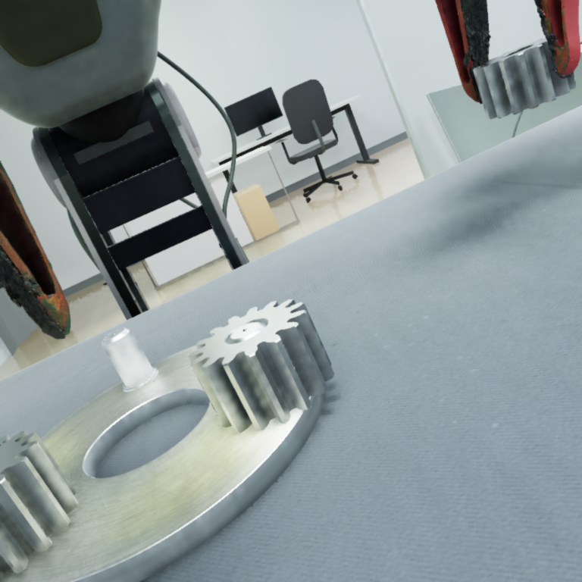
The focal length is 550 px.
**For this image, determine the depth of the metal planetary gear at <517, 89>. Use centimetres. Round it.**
26 centimetres

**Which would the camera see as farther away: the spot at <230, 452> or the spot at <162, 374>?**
The spot at <162, 374>

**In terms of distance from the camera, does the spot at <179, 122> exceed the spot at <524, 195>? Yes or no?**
Yes

